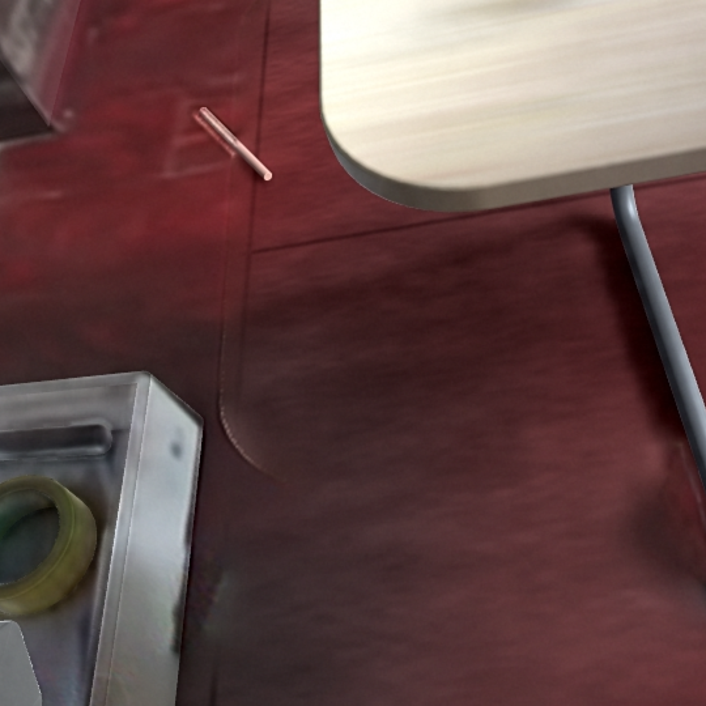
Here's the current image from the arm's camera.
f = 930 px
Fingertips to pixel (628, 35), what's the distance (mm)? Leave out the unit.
284

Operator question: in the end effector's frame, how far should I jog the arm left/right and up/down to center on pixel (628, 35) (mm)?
right 74 and up 34

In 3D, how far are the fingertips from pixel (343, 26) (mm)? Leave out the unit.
316

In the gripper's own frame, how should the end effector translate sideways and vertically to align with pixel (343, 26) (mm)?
left 32 and up 33

